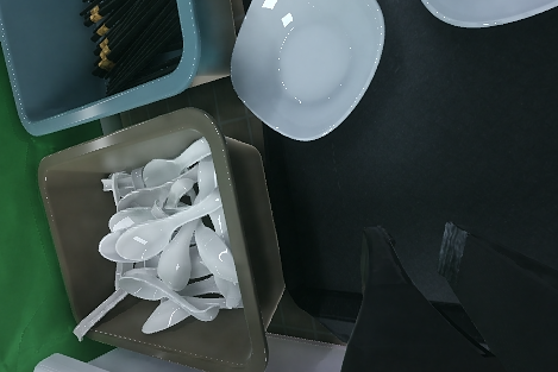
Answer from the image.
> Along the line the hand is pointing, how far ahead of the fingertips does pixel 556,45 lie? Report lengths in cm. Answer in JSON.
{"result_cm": 10.0}
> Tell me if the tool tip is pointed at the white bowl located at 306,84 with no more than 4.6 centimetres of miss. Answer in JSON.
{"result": false}
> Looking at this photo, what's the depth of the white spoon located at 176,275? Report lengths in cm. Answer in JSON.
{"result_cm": 29.5}
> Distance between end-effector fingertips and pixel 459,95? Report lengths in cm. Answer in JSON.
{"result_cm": 14.6}
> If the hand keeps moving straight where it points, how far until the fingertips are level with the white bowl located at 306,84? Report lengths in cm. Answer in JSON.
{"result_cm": 17.4}
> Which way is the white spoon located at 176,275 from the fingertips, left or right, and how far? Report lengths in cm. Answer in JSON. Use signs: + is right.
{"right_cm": -17.2}
